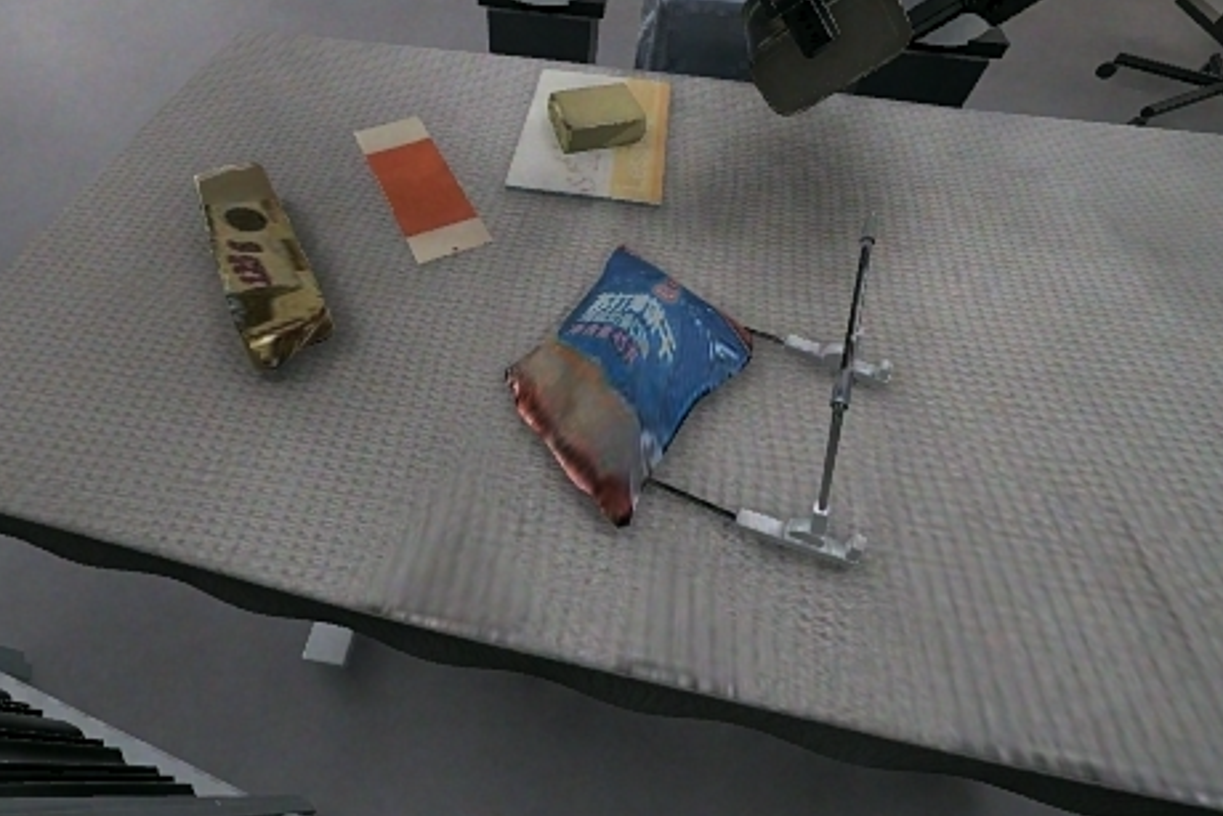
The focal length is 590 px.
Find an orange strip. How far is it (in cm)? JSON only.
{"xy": [400, 166], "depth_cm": 57.9}
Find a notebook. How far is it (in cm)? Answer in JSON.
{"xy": [562, 174], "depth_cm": 56.6}
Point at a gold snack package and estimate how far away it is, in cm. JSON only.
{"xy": [275, 264], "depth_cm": 44.0}
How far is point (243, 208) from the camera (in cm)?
47.6
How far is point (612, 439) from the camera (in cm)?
38.4
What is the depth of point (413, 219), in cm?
53.2
